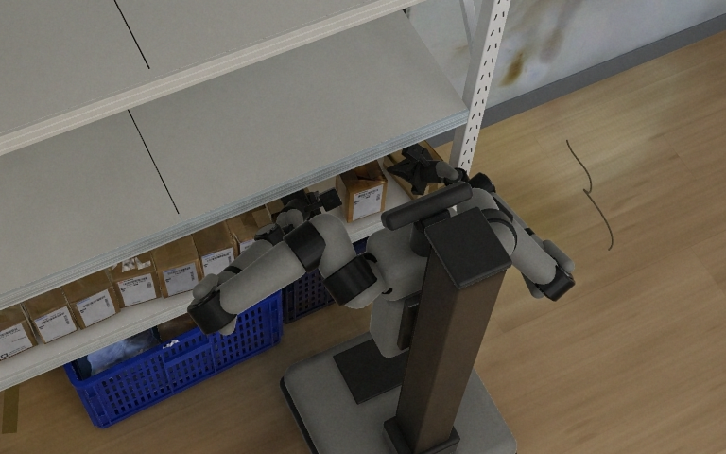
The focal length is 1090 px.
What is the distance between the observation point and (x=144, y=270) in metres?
2.505

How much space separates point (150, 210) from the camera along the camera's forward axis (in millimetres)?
2339

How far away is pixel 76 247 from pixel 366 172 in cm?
73.7

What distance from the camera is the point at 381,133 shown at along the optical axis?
8.083 feet

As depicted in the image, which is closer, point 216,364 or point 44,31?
point 44,31

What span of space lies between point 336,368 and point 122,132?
0.869 meters

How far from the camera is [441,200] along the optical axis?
2.017m

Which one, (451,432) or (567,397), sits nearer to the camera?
(451,432)

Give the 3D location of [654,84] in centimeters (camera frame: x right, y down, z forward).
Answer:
(97.3, -47.5, 364.9)

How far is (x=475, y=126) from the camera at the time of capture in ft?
8.450

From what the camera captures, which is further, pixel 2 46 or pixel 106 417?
pixel 106 417

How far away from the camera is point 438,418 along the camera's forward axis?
2.508 meters

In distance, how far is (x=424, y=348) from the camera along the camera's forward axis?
2.222 meters

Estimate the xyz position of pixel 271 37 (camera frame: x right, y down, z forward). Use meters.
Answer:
(-0.163, -0.338, 1.950)

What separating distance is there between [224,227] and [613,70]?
164.8 cm

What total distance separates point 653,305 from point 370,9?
5.318 ft

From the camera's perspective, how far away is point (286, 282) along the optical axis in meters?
2.111

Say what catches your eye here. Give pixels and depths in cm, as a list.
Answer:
- blue plastic crate [268,324]: 299.4 cm
